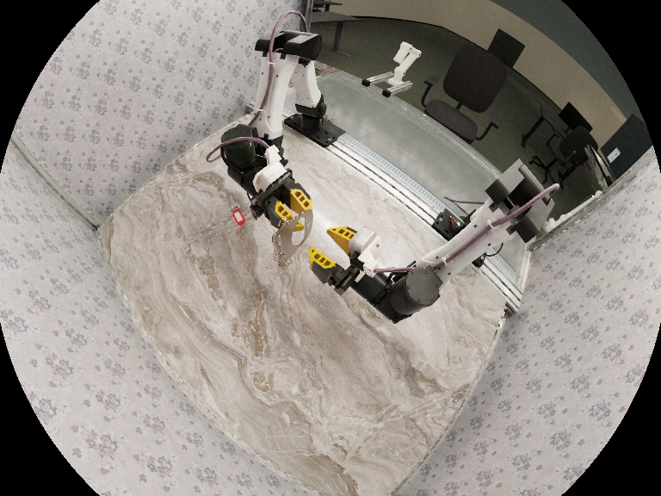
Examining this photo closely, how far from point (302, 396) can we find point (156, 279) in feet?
1.44

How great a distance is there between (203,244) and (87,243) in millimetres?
398

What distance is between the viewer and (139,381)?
271 mm

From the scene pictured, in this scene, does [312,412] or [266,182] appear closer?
[266,182]

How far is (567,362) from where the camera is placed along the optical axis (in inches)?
10.41

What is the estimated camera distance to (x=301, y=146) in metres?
0.69

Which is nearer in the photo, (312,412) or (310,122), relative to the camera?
(312,412)

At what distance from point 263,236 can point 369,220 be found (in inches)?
10.84

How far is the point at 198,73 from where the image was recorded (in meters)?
0.51

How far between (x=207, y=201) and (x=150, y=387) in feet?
1.57

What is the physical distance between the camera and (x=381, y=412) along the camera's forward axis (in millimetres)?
414

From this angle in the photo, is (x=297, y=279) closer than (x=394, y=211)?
Yes

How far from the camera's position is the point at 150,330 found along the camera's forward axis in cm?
41.0

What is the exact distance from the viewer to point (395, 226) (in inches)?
24.07

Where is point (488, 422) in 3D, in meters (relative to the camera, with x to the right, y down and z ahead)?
(0.377, 0.416, 0.354)

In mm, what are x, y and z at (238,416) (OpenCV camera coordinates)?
(-191, 351, 372)

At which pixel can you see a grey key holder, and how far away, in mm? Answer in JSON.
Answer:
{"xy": [286, 228], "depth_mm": 341}

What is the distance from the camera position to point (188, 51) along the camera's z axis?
42.2 cm
